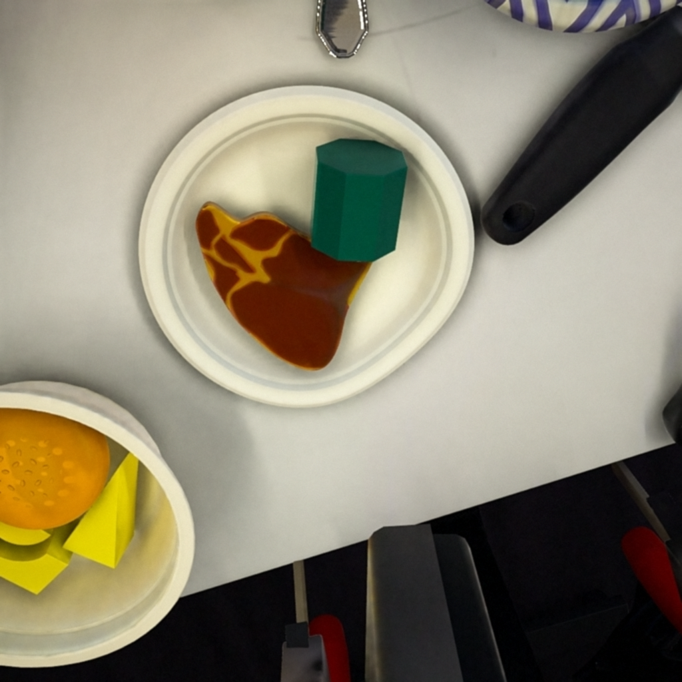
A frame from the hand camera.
> dist the black handled utensil at (626, 97) to the yellow wedge block at (93, 543)?
32.1 cm
> What's the distance from my viewpoint to the toy steak at (294, 285)?
35.3 cm
> Tell me how far into the scene the silver fork at (335, 21) sits, measured from the camera.
31.9 cm
> For this image, determine the depth of the black handled utensil at (626, 97).
32.0 cm
> How far into the scene is the green block at (373, 168), counting from the camera?
30.8 cm
> Please determine how far apart the green block at (373, 168) and the silver fork at (335, 21) are.
6.7 cm
